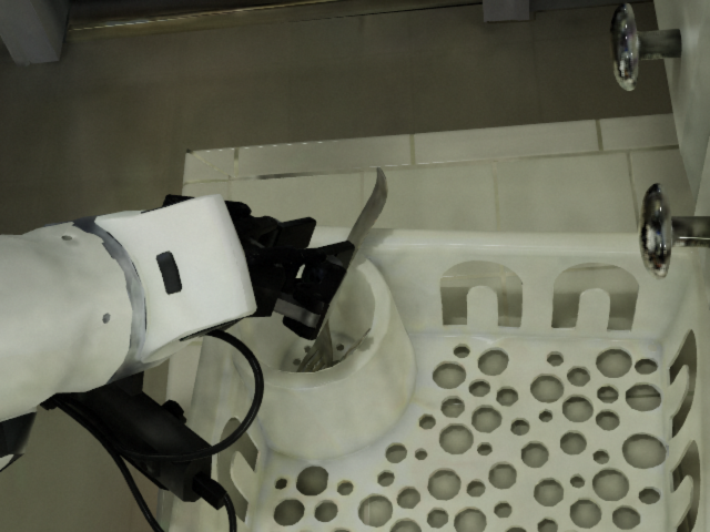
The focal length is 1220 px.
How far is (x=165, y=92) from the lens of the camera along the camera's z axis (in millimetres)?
2319

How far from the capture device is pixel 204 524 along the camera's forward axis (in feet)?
2.515

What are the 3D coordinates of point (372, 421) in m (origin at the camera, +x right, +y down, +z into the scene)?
(0.012, 0.110, 0.861)

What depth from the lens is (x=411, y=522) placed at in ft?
2.821

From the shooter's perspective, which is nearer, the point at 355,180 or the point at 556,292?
the point at 556,292

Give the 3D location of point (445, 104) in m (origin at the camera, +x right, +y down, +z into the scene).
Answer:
(0.164, -0.293, 2.220)

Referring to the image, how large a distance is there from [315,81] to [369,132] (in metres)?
0.165

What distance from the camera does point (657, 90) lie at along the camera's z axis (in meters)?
2.178

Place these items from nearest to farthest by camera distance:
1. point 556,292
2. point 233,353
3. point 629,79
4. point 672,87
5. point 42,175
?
1. point 629,79
2. point 672,87
3. point 233,353
4. point 556,292
5. point 42,175

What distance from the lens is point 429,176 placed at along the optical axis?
1014mm

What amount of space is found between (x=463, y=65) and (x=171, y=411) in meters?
1.657

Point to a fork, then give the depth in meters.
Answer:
(366,214), 0.825 meters

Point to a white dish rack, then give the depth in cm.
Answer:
(337, 431), 85.2 cm

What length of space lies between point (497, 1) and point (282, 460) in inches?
61.24

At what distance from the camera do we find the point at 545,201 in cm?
98.7

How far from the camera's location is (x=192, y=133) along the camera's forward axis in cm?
225.8

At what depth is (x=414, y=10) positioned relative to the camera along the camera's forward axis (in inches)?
92.54

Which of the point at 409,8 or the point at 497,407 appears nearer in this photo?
the point at 497,407

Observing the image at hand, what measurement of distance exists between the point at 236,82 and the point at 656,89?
0.772 m
